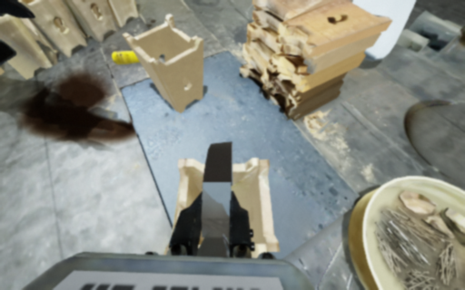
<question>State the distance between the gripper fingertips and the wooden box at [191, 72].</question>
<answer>31.4 cm</answer>
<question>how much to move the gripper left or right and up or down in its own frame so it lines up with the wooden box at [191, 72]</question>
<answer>left: 7.4 cm, up: 8.7 cm</answer>
